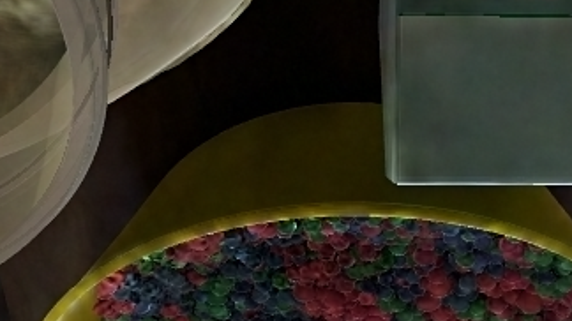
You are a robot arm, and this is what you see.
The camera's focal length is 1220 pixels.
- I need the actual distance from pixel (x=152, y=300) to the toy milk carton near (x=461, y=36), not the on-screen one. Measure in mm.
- 142 mm
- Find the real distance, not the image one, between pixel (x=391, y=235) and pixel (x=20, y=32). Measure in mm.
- 174 mm
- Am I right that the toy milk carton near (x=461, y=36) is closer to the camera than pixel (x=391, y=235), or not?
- yes
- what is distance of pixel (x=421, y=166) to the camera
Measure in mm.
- 245 mm
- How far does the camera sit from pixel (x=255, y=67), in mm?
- 330 mm
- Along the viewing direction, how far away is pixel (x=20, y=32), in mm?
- 168 mm
